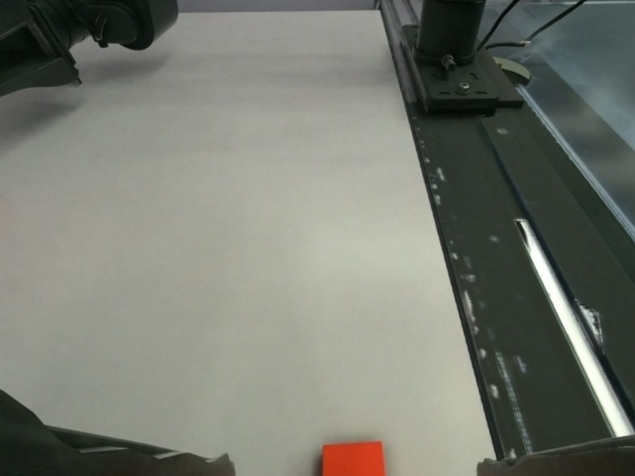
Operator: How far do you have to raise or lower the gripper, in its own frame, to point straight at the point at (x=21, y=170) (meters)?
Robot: up: 0.077 meters
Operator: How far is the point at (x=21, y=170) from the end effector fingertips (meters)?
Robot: ~0.358 meters
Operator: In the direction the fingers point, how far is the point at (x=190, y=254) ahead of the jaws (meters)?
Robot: ~0.152 meters
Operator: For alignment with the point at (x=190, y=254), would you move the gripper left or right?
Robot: left
